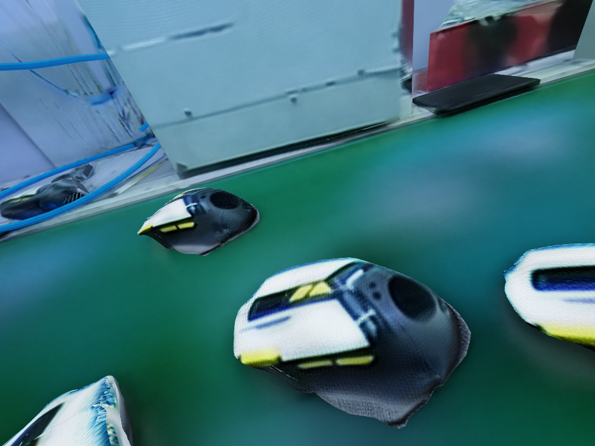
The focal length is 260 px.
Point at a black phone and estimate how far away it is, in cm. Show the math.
Location: (473, 96)
Edges: (421, 107), (522, 76)
Apparent size = √((522 − 421)² + (107 − 76)²) = 106 px
True size ≈ 16.3 cm
Depth = focal length × true size / apparent size = 260 × 16.3 / 106 = 40.0 cm
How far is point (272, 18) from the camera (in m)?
0.280
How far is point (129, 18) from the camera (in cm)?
26.1
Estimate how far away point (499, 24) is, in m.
0.426
